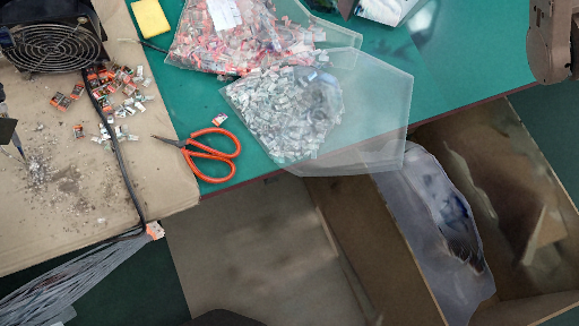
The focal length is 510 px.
### Quick one: the surface at (536, 298) or the black power cord near (117, 149), which is farther out from the camera?
surface at (536, 298)

### Quick one: the surface at (578, 320) or the surface at (29, 236), which is farther out from the camera?
surface at (578, 320)

### Quick one: the surface at (164, 294) or the yellow sponge near (152, 27), which is farther out from the camera?
surface at (164, 294)

### Quick one: the surface at (180, 226) or the surface at (104, 77), which is farther out from the camera?
surface at (180, 226)

### What's the camera's distance to the orange scissors near (214, 156), in millimeters? Just the number.
694

### Give the 3D distance separating the orange scissors near (214, 156) and the surface at (180, 226). Report lengths in millimeters. Just the number.
765

### Depth reading at the surface at (214, 148), in millimeters? Just the number.
710

### How far apart, point to point, are the black power cord near (117, 149) and the yellow sponge near (152, 27), in millimeters? Just the number.
201

